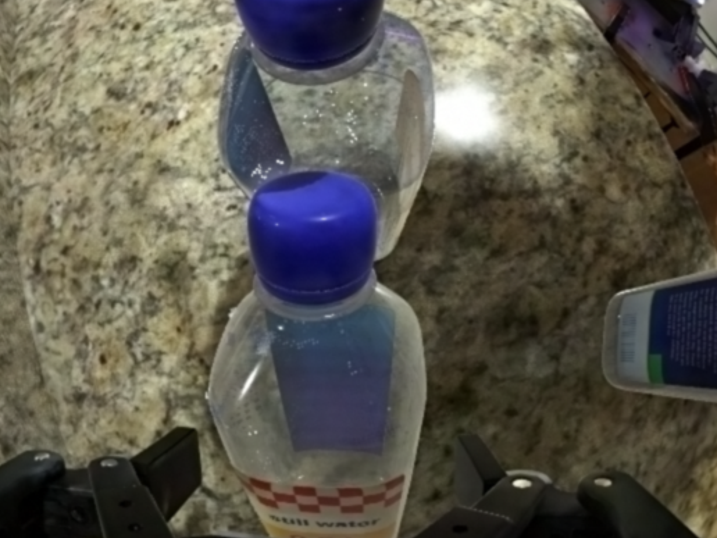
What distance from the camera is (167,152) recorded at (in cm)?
25.1

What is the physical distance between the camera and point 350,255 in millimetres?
91

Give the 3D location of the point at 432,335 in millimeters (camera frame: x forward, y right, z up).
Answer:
(233, 41, -37)

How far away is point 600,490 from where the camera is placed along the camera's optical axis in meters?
0.074

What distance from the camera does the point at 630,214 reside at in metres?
0.243

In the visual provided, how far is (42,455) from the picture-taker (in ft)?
0.266

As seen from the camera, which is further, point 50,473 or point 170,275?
point 170,275

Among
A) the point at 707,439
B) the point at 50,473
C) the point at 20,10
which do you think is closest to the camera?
the point at 50,473

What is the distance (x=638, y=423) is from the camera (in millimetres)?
222

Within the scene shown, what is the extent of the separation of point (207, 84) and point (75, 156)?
10.9 cm

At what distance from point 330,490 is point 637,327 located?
0.176 m

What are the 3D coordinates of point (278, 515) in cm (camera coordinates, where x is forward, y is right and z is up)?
(12.9, -2.8, -8.4)

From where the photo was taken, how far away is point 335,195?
0.304ft

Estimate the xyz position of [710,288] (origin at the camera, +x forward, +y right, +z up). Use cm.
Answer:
(14.0, 14.9, -1.0)

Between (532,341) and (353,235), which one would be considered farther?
(532,341)

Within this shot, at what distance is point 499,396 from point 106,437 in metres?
0.239

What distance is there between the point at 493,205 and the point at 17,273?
32.2 cm

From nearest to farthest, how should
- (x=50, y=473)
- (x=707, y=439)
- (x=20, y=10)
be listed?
1. (x=50, y=473)
2. (x=707, y=439)
3. (x=20, y=10)

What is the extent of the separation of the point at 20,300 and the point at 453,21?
360 mm

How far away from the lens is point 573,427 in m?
0.223

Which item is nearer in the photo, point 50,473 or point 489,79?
point 50,473

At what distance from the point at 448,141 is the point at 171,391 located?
0.731 ft

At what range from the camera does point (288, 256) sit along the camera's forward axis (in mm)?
88
